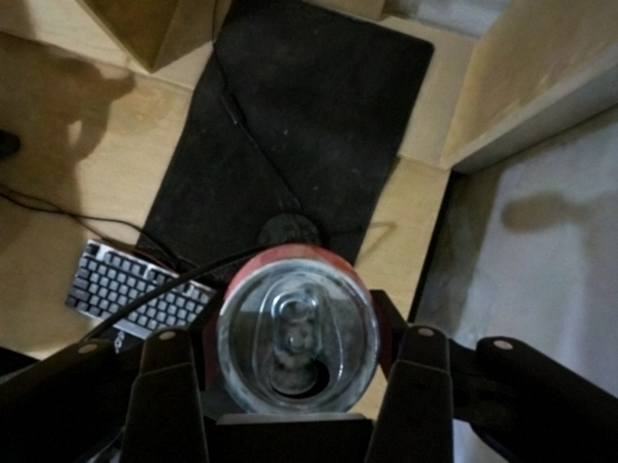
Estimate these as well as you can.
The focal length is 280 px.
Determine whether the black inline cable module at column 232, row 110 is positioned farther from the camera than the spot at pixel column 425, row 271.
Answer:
no
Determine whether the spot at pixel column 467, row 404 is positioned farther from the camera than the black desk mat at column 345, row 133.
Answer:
no
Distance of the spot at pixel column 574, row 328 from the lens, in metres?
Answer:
0.562 m
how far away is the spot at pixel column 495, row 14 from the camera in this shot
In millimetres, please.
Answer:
522 mm
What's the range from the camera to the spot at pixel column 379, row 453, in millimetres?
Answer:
42 mm
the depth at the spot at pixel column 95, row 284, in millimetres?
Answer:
511 mm
